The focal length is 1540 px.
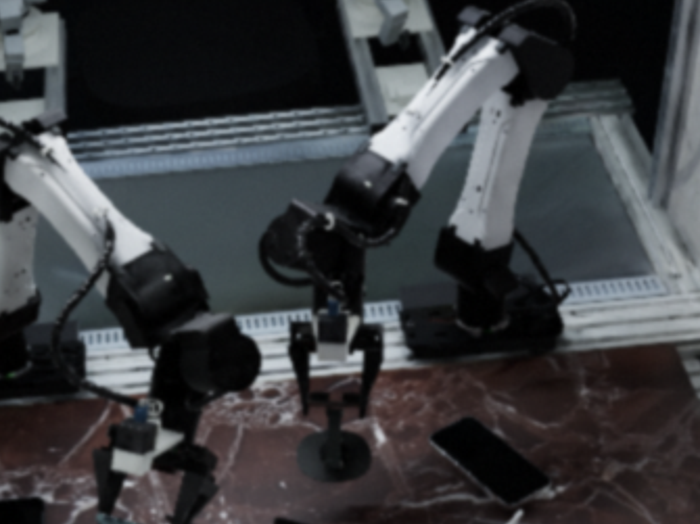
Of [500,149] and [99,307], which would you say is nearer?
[500,149]

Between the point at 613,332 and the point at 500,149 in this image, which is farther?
the point at 613,332

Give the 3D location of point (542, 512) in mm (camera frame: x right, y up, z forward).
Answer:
(218, -285, 1769)

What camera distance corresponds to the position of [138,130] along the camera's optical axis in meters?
2.401

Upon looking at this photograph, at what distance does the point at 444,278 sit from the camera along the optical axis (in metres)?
2.112

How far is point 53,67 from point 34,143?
0.976 metres

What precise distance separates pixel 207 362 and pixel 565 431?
59.3 centimetres

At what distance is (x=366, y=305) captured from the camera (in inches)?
80.91

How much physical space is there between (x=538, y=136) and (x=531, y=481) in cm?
73.0

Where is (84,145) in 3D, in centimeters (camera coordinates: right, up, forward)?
(-41.0, 18.2, 236.8)

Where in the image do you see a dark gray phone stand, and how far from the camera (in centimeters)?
(318,456), 172.1 centimeters

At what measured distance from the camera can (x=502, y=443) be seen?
1.841m

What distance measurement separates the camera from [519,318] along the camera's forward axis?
199.0cm

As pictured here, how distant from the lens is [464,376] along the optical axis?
194.7 centimetres

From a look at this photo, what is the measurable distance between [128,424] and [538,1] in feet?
2.228

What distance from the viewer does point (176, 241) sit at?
218.4cm

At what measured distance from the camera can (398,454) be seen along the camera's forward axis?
1841mm
